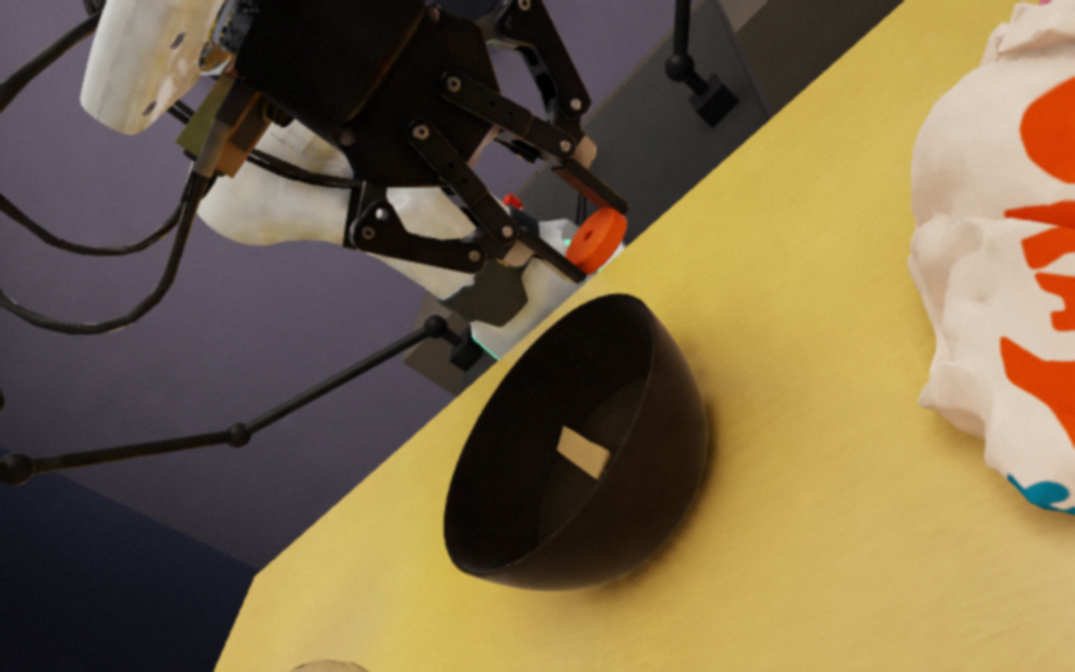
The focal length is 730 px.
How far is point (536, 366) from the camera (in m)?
0.47
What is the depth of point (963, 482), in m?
0.26
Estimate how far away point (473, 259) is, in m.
0.33
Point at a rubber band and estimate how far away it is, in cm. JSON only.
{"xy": [595, 464], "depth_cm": 41.4}
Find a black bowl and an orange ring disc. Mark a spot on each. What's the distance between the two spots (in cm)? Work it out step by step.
Black bowl: pixel (641, 417), depth ≈ 31.8 cm
Orange ring disc: pixel (585, 251), depth ≈ 34.8 cm
Gap across the image ≈ 7.9 cm
Depth gap = 34.8 - 31.8 = 3.0 cm
Straight-line distance = √(gap across the image² + depth gap²) = √(7.9² + 3.0²) = 8.5 cm
